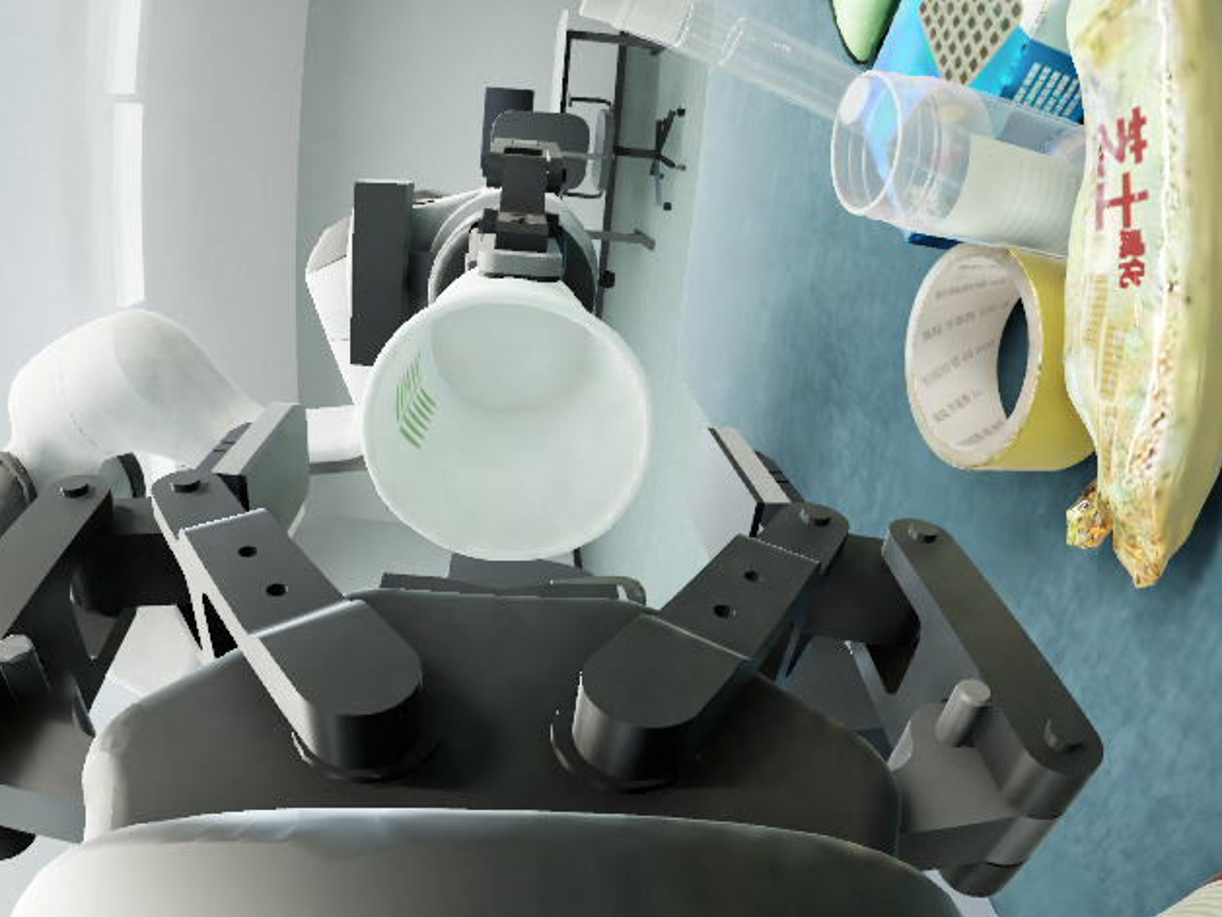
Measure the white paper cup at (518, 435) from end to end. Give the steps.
True size ≈ 7.0 cm
Opposite edges: (406, 323), (610, 527)
Size in the image = √((610 − 406)² + (527 − 323)²) = 288 px
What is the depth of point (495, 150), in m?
0.220
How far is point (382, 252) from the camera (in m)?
0.318
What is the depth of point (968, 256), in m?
0.235
